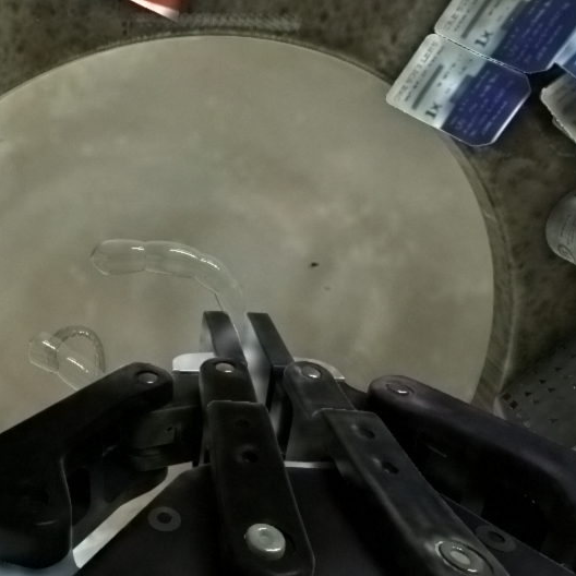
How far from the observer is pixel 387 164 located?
12.87 inches

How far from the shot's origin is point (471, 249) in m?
0.324

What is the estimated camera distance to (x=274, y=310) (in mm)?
434

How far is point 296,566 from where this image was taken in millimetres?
70

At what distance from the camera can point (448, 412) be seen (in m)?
0.126

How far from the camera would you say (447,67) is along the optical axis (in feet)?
0.776

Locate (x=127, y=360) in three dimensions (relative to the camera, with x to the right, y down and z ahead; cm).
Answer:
(-13.9, 6.0, 42.3)

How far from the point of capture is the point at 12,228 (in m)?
0.331

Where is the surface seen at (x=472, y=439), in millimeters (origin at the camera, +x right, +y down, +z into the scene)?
(32, 30, 120)

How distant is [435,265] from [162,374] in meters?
0.274

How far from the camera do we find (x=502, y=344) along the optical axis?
12.17 inches

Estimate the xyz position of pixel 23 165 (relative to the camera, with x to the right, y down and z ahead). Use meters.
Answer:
(-0.167, -0.077, 0.301)

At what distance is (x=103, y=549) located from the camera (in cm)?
7.4
